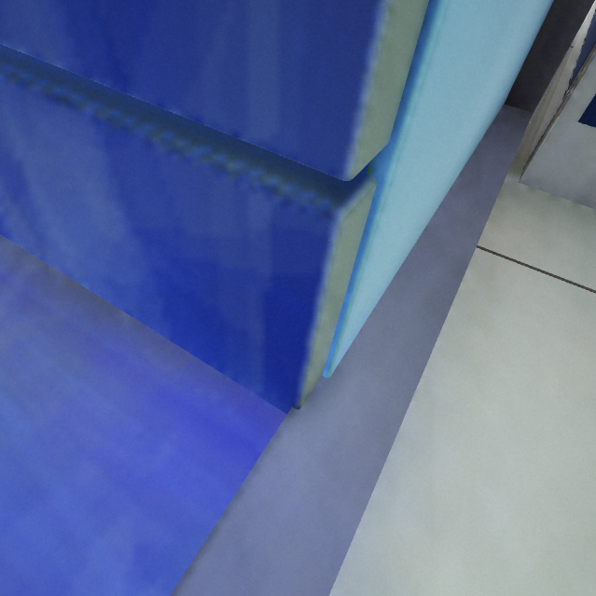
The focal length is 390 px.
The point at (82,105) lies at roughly 84 mm from the camera.
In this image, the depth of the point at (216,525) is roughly 99 mm.
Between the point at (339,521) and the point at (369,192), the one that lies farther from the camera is the point at (339,521).
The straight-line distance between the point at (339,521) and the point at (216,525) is 32 mm.
